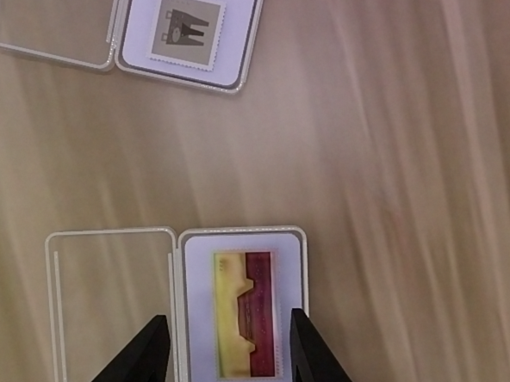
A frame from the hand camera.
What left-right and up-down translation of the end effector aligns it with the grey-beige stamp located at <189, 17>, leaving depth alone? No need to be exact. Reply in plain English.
Go 0.02 metres to the left and 0.09 metres up.
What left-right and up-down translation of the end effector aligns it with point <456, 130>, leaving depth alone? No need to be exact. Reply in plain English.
Go 0.10 metres to the right and 0.04 metres up.
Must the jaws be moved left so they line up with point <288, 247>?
no
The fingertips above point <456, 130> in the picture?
No.
